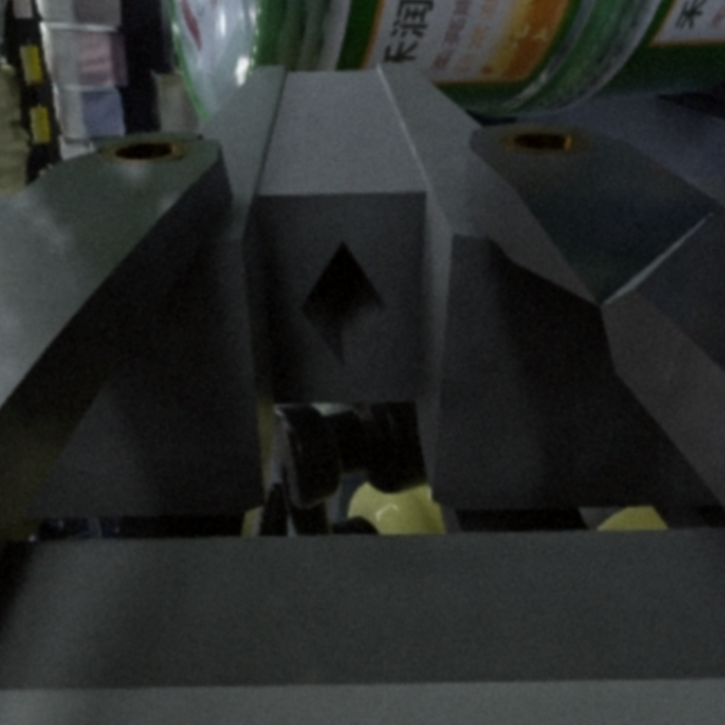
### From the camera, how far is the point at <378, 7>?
Somewhere near 15.2 centimeters.

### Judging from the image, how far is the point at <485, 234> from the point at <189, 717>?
Roughly 3.4 centimeters in a straight line.

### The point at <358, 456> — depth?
Roughly 18.5 centimeters from the viewpoint.

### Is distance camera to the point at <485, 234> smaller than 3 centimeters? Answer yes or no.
no

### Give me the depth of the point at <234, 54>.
15.7 centimeters or so.

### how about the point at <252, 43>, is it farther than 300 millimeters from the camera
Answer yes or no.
no

